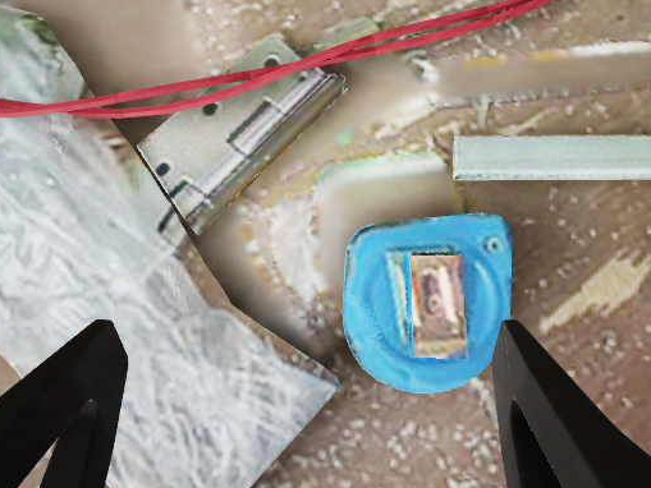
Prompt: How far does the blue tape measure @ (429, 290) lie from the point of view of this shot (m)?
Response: 0.170 m

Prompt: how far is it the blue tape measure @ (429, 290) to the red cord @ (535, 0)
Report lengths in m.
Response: 0.120 m

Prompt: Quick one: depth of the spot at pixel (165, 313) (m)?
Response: 0.182 m

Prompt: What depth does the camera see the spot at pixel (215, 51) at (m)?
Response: 0.217 m

